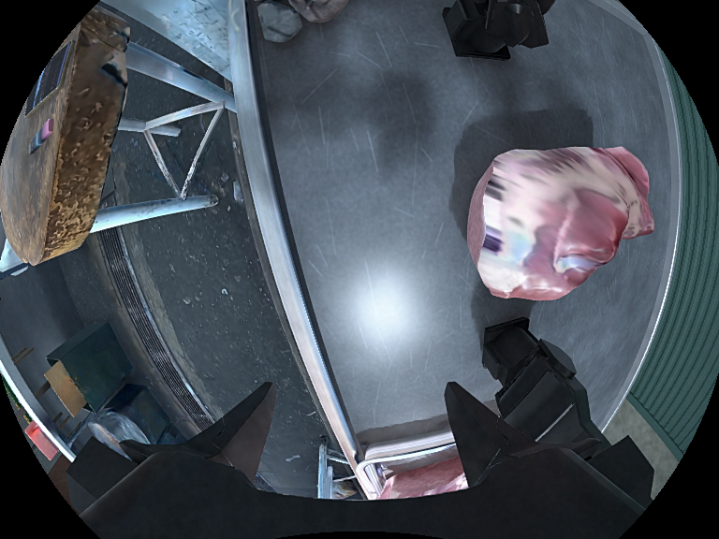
So how far away from us is point 123,260 in this picture in m? Roughly is fine. Leave out the unit. 1.06
So how far away from us is the metal chopping block stand at 117,214 in this picture in m? Roughly is fine. Leave out the unit. 0.43
So how far away from us is the metal floor drain grate at 142,328 in this picture in m? Roughly is fine. Leave out the unit. 1.20
So how far away from us is point 361,469 in this picture in m? Roughly is fine. Leave out the unit. 0.32
